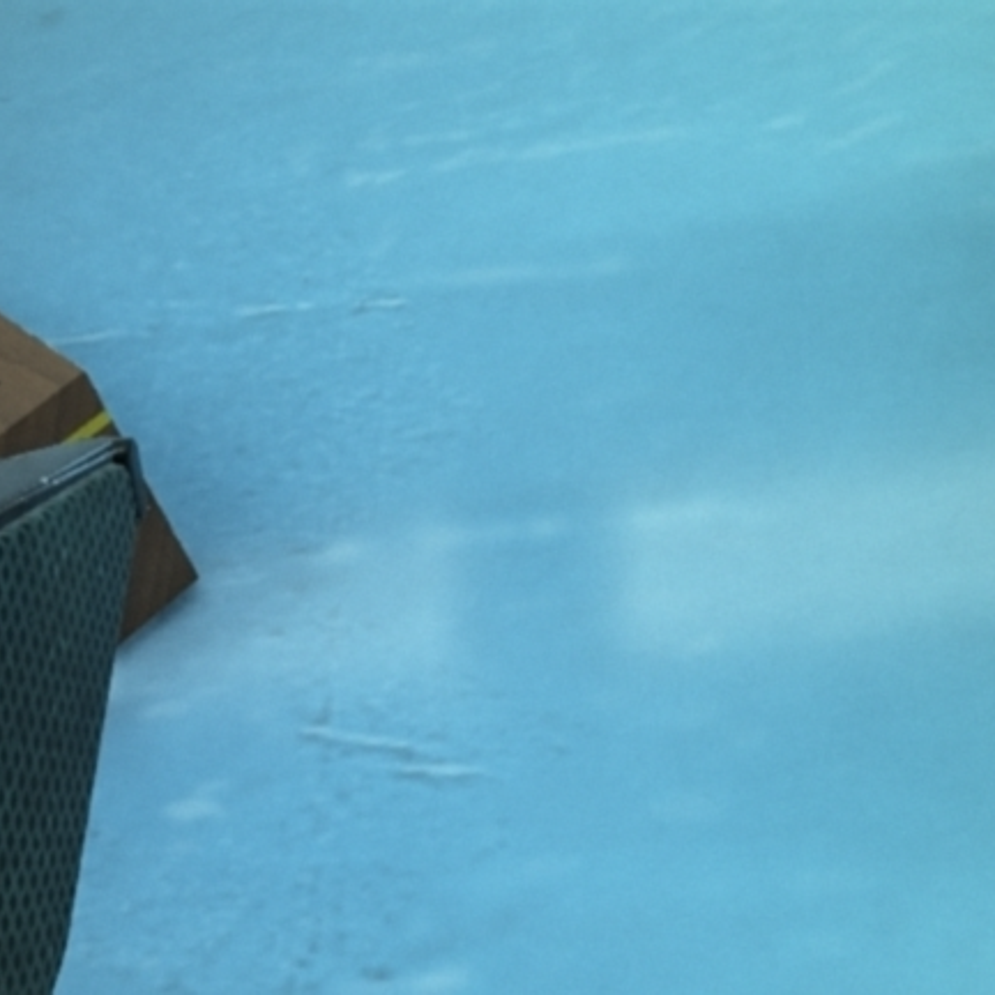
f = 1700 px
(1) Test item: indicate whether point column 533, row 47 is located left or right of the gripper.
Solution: Compared with the jaws, point column 533, row 47 is off to the left.
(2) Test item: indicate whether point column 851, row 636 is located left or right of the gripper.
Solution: Compared with the jaws, point column 851, row 636 is off to the right.
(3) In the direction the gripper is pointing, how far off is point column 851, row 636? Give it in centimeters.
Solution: Measured along the approach axis, the fingertips are short of point column 851, row 636 by 7.9 cm.
